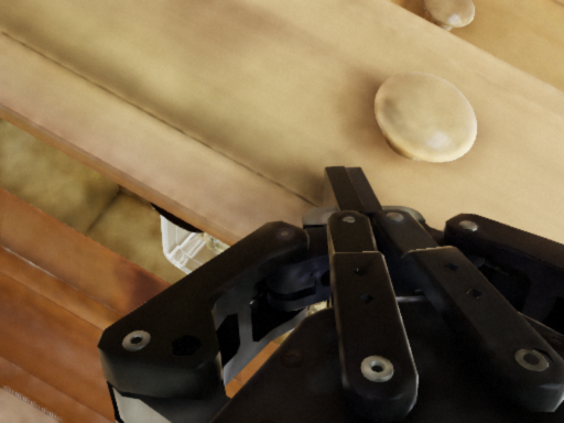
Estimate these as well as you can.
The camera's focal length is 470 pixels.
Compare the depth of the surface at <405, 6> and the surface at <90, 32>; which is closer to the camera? the surface at <90, 32>
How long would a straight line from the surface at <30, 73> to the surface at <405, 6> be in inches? 11.6 inches
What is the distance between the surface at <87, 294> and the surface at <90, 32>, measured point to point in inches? 5.3 inches
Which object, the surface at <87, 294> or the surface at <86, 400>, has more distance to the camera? the surface at <87, 294>
